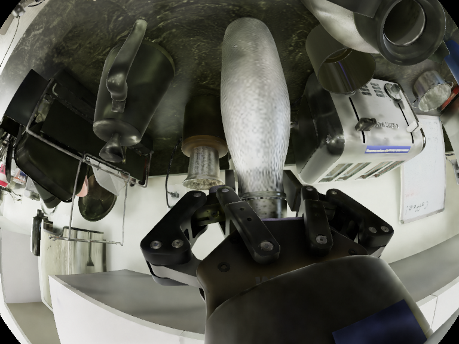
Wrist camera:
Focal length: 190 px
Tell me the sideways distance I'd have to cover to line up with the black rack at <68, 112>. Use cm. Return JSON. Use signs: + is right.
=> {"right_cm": -36.8}
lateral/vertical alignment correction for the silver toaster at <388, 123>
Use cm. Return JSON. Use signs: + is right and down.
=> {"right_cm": 27.9, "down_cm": -5.7}
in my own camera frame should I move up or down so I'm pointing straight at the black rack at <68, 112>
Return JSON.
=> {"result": "up"}
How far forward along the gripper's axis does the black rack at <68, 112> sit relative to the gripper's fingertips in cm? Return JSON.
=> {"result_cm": 15.9}
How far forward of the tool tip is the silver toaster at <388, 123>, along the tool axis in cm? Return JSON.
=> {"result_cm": 11.0}
